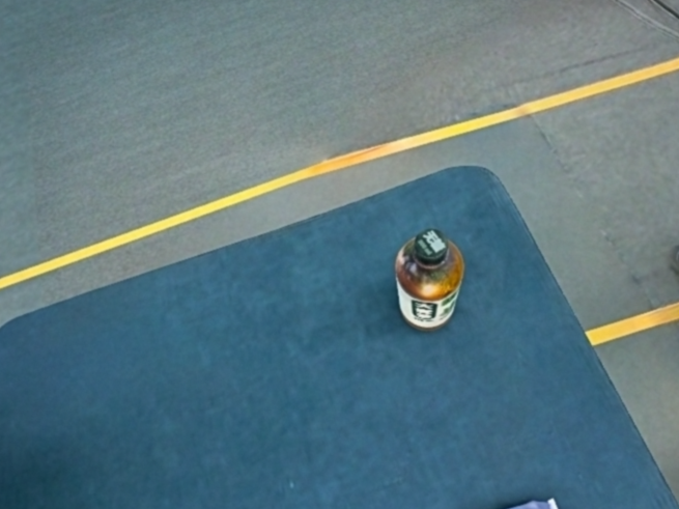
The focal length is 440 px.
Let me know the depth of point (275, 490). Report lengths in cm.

48.5 centimeters

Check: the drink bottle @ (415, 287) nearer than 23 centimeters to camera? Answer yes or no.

No

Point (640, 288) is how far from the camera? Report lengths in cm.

121.5 centimeters

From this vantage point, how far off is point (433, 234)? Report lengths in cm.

36.9 centimeters

